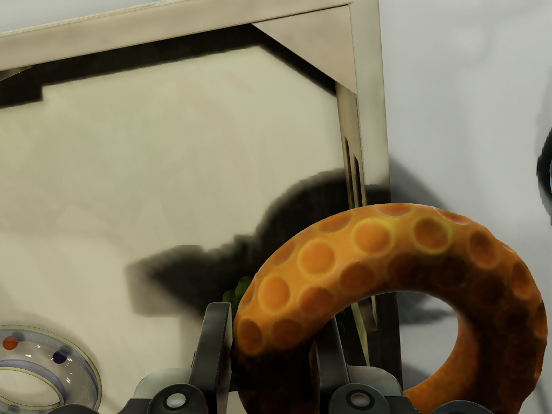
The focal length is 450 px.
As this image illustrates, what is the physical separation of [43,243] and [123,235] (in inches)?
1.53

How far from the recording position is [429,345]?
263 millimetres

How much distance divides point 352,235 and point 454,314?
173 millimetres

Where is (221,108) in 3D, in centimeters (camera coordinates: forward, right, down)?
(19.1, -2.3, -4.1)

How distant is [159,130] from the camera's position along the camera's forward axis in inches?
7.65

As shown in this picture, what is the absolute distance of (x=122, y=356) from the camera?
10.01 inches

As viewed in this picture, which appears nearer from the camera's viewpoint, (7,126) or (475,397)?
(475,397)

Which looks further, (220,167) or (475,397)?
(220,167)

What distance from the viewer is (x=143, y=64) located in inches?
7.15

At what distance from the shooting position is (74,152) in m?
0.198

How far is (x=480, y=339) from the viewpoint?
120mm

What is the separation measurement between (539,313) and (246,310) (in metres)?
0.078

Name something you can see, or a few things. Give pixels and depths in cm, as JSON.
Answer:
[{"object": "orange ring", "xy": [412, 242], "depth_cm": 10.7}]

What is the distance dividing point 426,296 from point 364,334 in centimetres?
6.7

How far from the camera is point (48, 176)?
0.664 ft

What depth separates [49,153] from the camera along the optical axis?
0.198 metres

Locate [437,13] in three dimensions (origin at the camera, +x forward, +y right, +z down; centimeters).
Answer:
(17.9, 6.4, -7.7)
